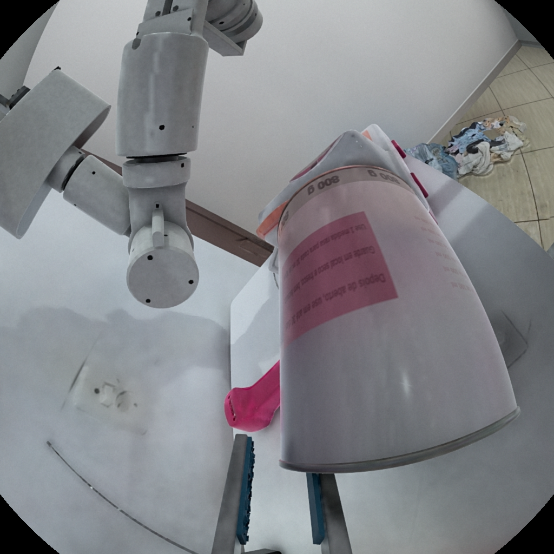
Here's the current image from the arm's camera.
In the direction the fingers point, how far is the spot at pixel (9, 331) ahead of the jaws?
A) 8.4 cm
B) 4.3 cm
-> A) 8.4 cm
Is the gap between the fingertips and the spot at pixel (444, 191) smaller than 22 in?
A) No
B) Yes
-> B) Yes
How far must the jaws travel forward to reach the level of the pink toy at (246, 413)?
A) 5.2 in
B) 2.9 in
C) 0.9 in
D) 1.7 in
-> A) 5.2 in
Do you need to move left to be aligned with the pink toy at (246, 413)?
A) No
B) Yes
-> B) Yes
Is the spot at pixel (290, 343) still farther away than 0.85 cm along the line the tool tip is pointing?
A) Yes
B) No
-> A) Yes
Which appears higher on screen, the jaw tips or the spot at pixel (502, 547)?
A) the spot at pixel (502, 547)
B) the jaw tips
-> B) the jaw tips
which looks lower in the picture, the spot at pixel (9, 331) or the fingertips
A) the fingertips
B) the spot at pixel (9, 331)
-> A) the fingertips
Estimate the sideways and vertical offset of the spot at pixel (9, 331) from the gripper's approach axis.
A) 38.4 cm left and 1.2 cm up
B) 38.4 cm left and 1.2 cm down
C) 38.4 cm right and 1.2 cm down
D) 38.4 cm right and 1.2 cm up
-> B) 38.4 cm left and 1.2 cm down
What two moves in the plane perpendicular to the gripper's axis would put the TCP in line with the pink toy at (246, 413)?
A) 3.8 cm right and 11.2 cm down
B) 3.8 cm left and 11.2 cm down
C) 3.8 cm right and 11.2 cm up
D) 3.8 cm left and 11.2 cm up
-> B) 3.8 cm left and 11.2 cm down
